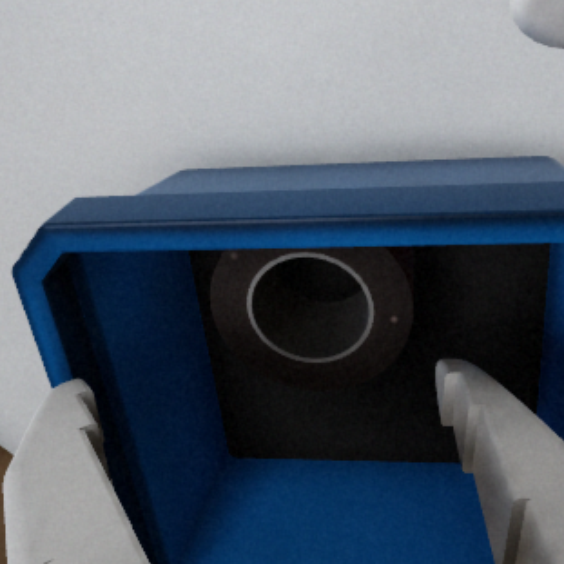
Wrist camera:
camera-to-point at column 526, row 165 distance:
14 cm
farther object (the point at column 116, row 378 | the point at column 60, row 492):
the point at column 116, row 378
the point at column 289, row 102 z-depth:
15 cm
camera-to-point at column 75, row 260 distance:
13 cm
